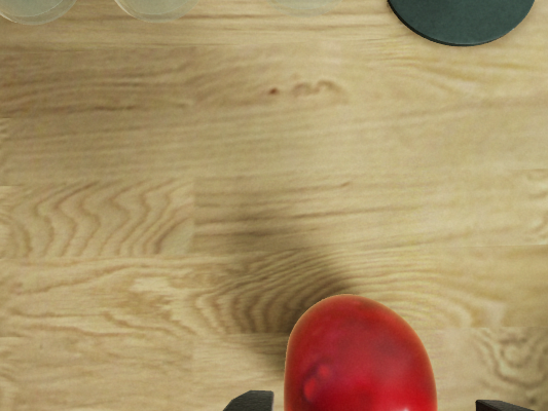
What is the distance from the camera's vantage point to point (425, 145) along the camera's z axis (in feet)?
0.727

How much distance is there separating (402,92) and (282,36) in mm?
96

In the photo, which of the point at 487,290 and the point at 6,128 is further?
the point at 6,128

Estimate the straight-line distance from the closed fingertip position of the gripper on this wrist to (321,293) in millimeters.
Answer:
88

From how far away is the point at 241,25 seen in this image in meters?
0.241

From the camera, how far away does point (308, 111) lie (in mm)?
229

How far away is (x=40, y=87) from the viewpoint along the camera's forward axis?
0.784 feet

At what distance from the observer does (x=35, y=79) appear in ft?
0.788

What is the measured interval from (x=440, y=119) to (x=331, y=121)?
0.247 ft

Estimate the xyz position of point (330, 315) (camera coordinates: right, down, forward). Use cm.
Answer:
(2.6, 5.1, 14.9)

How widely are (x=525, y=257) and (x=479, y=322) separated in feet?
0.171

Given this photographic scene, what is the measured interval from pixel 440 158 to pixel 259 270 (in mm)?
144

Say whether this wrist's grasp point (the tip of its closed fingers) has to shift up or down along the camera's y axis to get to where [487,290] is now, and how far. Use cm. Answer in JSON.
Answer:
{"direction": "up", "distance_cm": 2.9}

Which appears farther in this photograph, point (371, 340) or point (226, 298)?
point (226, 298)

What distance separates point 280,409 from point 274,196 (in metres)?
0.133

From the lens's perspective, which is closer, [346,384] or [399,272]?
[346,384]

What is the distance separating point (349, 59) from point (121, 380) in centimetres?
26.5

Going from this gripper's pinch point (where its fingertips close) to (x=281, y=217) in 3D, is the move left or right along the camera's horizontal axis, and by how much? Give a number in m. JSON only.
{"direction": "left", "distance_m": 0.034}

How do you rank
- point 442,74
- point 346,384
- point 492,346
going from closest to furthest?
point 346,384, point 492,346, point 442,74

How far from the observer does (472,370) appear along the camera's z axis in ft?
0.652

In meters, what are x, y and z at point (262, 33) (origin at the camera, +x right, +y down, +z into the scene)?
(-0.008, -0.127, 0.239)

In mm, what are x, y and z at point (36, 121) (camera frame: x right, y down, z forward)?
(-171, -60, 235)

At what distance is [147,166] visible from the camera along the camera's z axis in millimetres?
227

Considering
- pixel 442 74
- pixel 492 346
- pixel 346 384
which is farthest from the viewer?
pixel 442 74

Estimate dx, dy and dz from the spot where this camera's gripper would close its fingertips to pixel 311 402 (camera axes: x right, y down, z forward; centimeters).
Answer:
(-2.4, -0.4, 0.5)

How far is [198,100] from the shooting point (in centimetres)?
23.3

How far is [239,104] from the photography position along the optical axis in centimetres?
23.1
